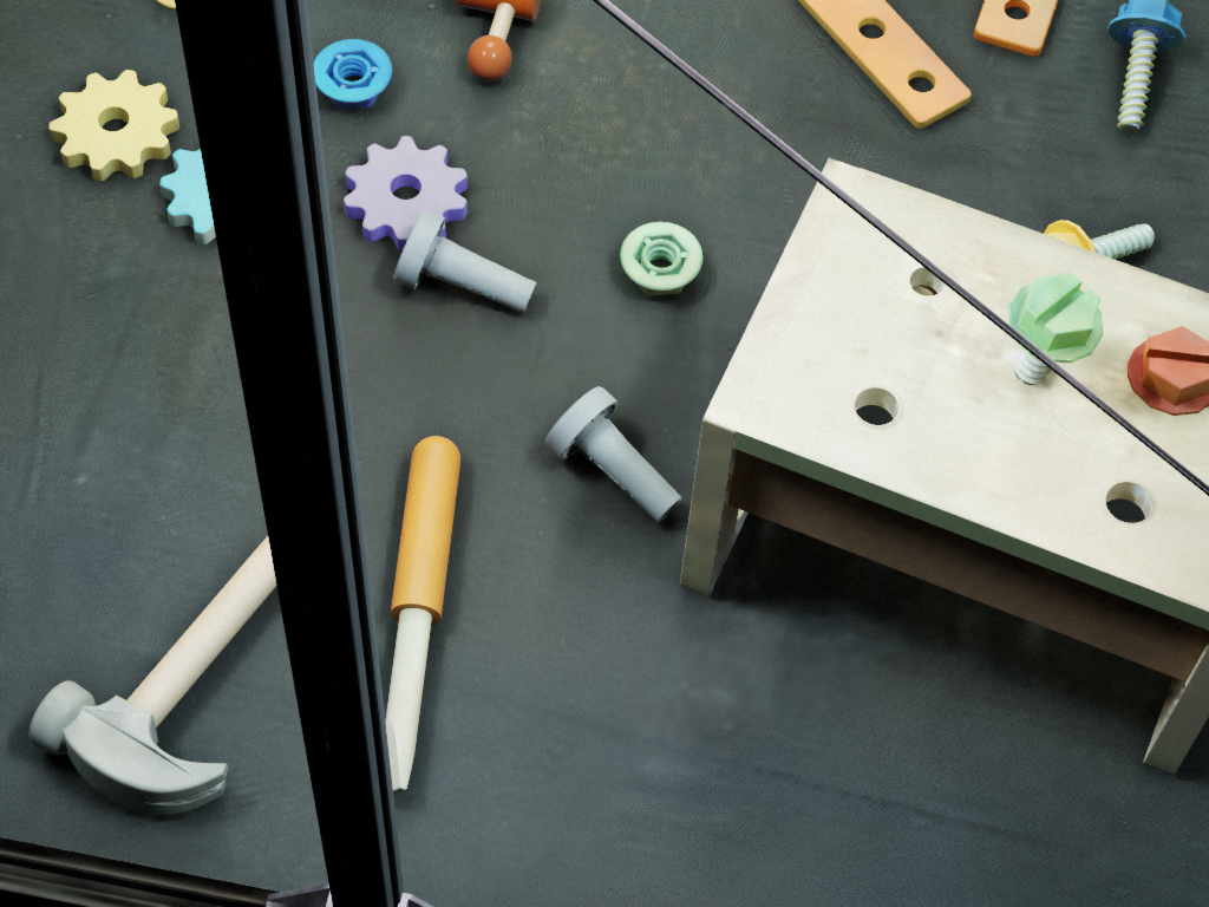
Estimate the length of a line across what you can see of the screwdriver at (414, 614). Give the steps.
True size ~ 2.0 cm
Endpoints: (390, 612), (441, 618)
Size in pixels = sqrt((441 - 390)**2 + (618 - 612)**2) = 51 px
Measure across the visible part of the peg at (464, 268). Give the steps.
True size ~ 5.6 cm
Endpoints: (406, 243), (531, 297)
Size in pixels = sqrt((531 - 406)**2 + (297 - 243)**2) = 136 px
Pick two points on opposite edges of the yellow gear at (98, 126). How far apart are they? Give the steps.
True size ~ 5.5 cm
Endpoints: (49, 132), (178, 119)
Size in pixels = sqrt((178 - 49)**2 + (132 - 119)**2) = 130 px
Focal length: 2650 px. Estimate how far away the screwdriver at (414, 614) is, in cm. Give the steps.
Distance from the camera = focal length * true size / size in pixels = 2650 * 2.0 / 51 = 103.9 cm
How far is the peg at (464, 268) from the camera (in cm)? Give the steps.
Distance from the camera = focal length * true size / size in pixels = 2650 * 5.6 / 136 = 109.1 cm
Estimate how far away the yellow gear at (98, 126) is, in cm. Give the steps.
Distance from the camera = focal length * true size / size in pixels = 2650 * 5.5 / 130 = 112.1 cm
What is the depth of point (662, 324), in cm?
111.0
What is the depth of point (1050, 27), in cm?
119.7
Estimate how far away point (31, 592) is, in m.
1.038
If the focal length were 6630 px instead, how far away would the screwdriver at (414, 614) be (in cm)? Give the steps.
Distance from the camera = focal length * true size / size in pixels = 6630 * 2.0 / 51 = 260.0 cm
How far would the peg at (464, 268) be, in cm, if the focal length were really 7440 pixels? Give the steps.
Distance from the camera = focal length * true size / size in pixels = 7440 * 5.6 / 136 = 306.4 cm
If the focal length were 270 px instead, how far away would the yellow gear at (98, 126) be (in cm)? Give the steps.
Distance from the camera = focal length * true size / size in pixels = 270 * 5.5 / 130 = 11.4 cm
